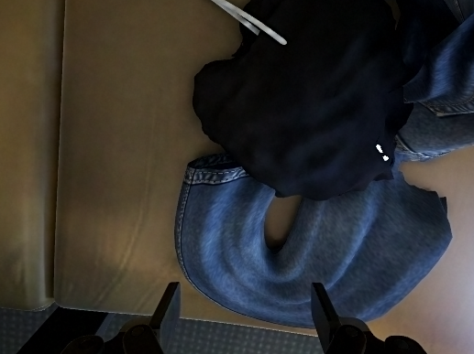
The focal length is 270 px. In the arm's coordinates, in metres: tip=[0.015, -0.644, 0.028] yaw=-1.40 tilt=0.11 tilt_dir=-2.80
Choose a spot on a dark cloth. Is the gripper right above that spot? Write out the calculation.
Dark cloth: pixel (327, 83)
Going straight down, the gripper lands at: (245, 225)
Error right in the image: about 0.059 m
Error up in the image: about 0.127 m
Image right, in the arm's axes = (cos(yaw), sin(yaw)) = (cos(-1.40), sin(-1.40)) = (0.170, -0.985)
Image up, in the arm's axes = (-sin(yaw), cos(yaw)) = (0.985, 0.170)
Move = error right * image right + error up * image up = 0.059 * (0.170, -0.985) + 0.127 * (0.985, 0.170) = (0.135, -0.037) m
Goal = tip + move = (0.015, -0.644) + (0.135, -0.037) = (0.150, -0.681) m
Length of the move = sqrt(0.135^2 + (-0.037)^2) = 0.140 m
Lined up (within 0.02 m)? 0.140 >= 0.02, so no
